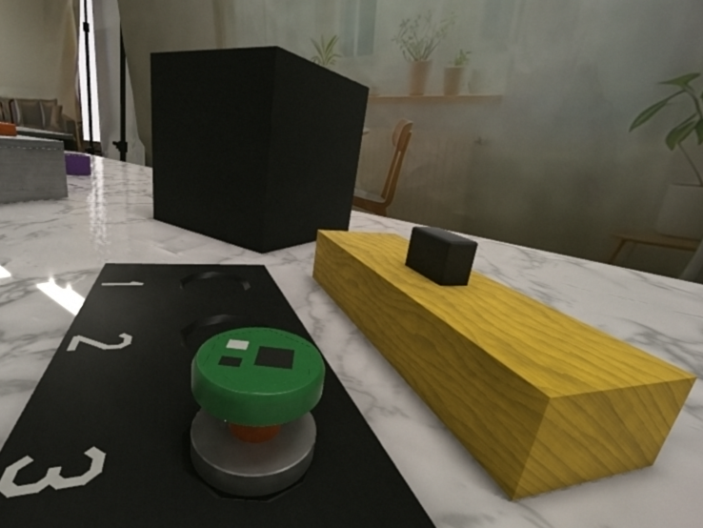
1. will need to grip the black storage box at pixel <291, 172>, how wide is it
about 19.7 centimeters
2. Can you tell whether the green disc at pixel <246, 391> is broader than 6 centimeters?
no
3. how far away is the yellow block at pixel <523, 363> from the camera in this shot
about 10.3 centimeters
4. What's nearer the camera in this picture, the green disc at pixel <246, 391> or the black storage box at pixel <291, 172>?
the green disc
